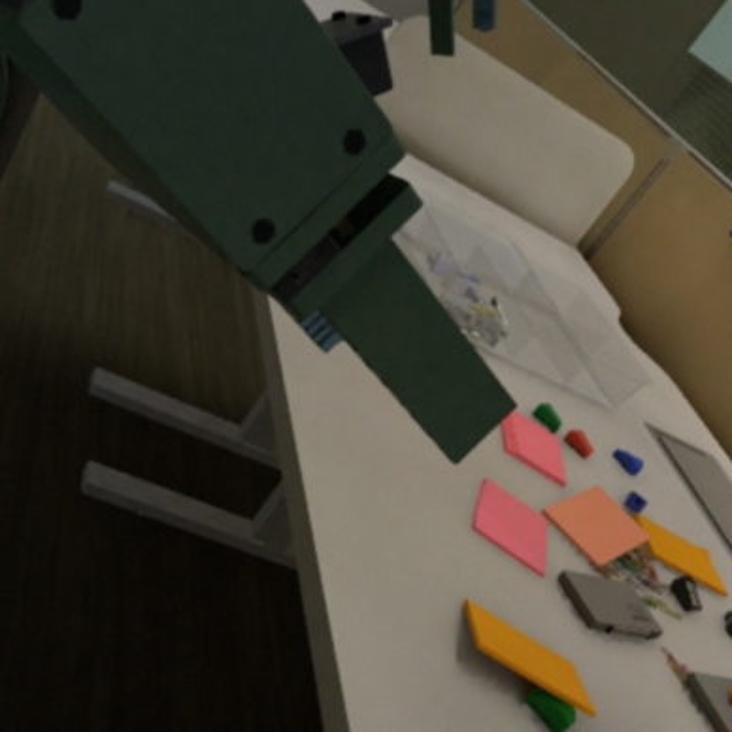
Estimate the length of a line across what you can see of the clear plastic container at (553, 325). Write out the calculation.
True span ≈ 35.3 cm
Edges: (415, 255), (652, 381)
Apparent span = √((652 - 415)² + (381 - 255)²) = 268 px
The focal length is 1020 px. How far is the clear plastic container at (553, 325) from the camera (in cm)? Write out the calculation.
Depth = focal length × true span / apparent span = 1020 × 35.3 / 268 = 134.4 cm
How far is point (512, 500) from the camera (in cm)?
96.7
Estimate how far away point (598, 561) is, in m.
0.962
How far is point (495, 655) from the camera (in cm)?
71.9
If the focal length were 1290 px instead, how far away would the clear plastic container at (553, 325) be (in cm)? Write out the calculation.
Depth = focal length × true span / apparent span = 1290 × 35.3 / 268 = 169.9 cm
